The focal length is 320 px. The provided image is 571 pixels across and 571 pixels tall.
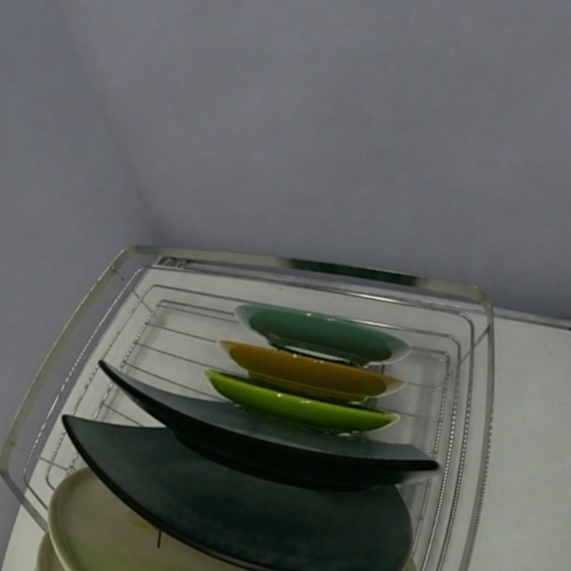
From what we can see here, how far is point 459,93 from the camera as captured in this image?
212 millimetres

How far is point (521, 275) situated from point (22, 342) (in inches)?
25.20

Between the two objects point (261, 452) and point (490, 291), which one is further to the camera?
point (490, 291)

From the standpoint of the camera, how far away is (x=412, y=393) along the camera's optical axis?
0.945 ft

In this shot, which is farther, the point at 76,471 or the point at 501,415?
the point at 501,415

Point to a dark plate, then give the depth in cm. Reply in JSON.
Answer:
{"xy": [192, 426], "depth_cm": 10.1}

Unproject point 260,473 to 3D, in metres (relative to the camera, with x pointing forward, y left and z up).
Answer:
(0.117, 0.012, -0.078)

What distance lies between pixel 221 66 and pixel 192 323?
31.5 cm

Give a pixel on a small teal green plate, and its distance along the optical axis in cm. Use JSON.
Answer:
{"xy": [346, 337], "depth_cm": 19.7}

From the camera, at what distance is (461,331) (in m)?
0.320

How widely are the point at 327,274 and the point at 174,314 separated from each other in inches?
8.95

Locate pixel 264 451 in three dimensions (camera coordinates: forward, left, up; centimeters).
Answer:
(9.1, 0.8, -5.2)

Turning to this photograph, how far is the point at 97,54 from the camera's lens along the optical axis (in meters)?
0.297

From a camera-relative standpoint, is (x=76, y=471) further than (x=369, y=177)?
No

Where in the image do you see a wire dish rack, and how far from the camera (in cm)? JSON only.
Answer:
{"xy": [37, 384], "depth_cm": 25.9}

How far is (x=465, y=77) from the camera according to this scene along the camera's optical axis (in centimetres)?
19.9

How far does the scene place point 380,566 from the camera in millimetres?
74

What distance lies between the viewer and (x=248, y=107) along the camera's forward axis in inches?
12.05

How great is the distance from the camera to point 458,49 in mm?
183

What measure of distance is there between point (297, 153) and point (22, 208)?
0.346 metres
